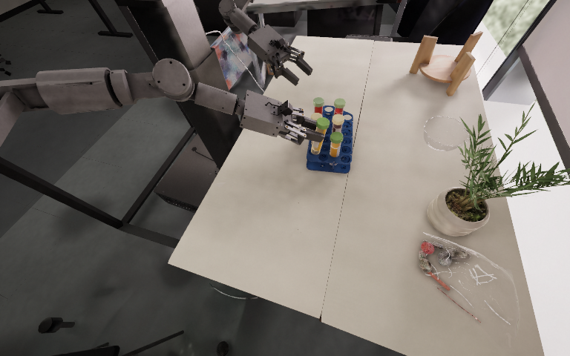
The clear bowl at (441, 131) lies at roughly 70.6 centimeters from the camera.
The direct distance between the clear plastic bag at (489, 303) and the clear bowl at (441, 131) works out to 49.4 centimeters.
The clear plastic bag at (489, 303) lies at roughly 42.6 centimeters from the camera.
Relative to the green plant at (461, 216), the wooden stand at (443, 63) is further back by 35.3 centimeters.
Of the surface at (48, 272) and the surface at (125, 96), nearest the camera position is the surface at (125, 96).
